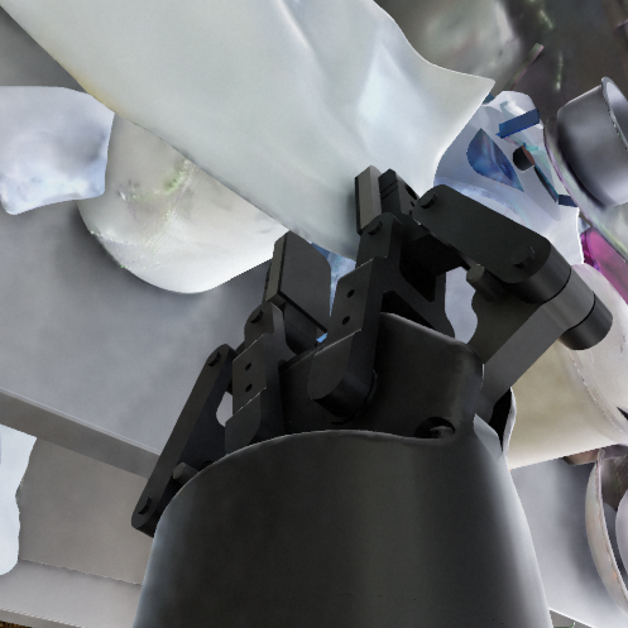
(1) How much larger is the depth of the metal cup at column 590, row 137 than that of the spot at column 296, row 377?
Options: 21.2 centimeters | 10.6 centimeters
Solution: 21.2 centimeters
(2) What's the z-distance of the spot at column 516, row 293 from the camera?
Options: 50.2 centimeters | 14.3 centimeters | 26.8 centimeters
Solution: 14.3 centimeters
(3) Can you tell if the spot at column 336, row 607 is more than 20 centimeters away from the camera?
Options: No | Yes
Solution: No
